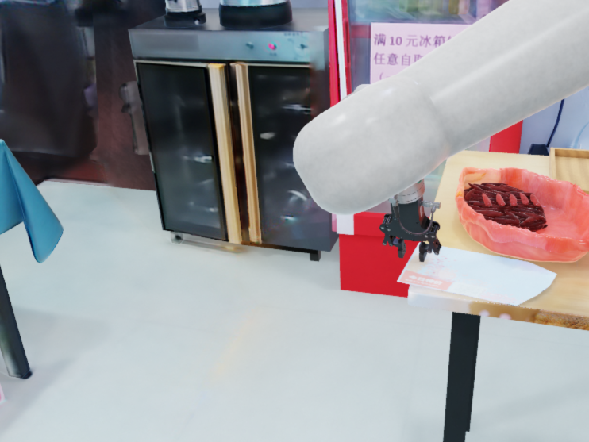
- the wooden tray at <563, 152> depth estimate: 139.1 cm.
- further back: the paper sheet at <497, 280> or the point at <188, 205>: The point at <188, 205>.
- the point at <422, 217>-the point at <492, 20> closer to camera: The point at <492, 20>.
- the red container at <577, 232> depth from viewpoint: 111.2 cm.
- the point at <460, 253> camera distance: 108.2 cm.
- camera-to-point at <477, 178> distance: 126.9 cm.
- the point at <248, 189> range from camera: 239.3 cm.
- the point at <454, 278> depth value: 101.8 cm.
